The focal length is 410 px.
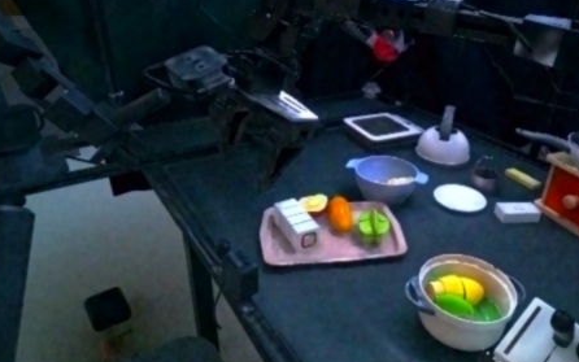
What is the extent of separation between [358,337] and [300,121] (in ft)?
0.88

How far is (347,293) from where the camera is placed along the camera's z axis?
55.1cm

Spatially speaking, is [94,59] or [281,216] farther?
[94,59]

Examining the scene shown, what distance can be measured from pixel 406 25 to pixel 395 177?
1.550 feet

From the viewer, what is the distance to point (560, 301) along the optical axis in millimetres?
515

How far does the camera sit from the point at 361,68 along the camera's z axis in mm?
1285

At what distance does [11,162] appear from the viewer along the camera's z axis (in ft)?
2.51

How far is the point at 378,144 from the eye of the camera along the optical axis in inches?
36.58

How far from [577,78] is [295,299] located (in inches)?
28.83

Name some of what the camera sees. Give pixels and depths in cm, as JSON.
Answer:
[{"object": "white toy induction cooker", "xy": [381, 126], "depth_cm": 99.3}, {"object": "white pot", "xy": [456, 334], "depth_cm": 44.5}]

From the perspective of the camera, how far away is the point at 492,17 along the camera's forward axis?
12.15 inches

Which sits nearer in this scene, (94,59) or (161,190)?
(161,190)

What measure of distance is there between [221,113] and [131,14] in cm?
54.5

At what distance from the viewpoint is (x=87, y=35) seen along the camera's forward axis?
0.91 m

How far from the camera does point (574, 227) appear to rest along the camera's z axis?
64.1 centimetres

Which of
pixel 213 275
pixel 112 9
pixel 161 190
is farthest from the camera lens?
pixel 112 9

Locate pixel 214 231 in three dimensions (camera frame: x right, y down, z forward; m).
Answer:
(-0.111, 0.079, 0.686)

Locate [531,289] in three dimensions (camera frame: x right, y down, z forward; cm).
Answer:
(34.7, 15.7, 53.6)
